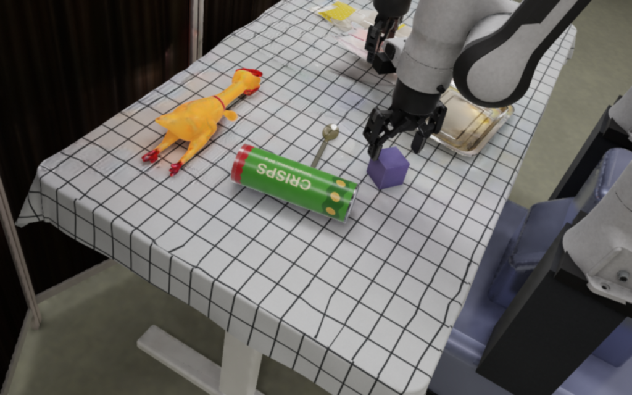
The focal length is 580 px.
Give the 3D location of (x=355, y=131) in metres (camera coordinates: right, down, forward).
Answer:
(0.080, -0.132, 1.154)

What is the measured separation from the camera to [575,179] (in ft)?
4.617

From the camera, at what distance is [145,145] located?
1.022 meters

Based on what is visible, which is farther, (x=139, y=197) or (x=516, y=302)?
(x=516, y=302)

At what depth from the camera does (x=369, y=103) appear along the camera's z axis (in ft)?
4.040

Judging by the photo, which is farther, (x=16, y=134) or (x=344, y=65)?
(x=344, y=65)

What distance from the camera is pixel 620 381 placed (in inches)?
49.77

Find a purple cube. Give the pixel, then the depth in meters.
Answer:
(393, 159), 1.029 meters

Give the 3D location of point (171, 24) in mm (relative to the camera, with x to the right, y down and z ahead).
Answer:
(-317, -378, 1260)

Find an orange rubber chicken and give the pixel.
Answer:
(194, 129)

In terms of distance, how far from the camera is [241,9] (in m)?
1.850

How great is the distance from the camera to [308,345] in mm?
809

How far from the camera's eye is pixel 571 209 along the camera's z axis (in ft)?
4.183

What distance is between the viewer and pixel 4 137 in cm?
114.1

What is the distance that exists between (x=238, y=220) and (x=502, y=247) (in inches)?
33.04

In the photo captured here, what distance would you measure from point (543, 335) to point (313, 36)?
840 millimetres

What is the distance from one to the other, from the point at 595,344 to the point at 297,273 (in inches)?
21.99

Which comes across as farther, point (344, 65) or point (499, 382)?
point (344, 65)

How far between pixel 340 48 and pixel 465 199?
52.5cm
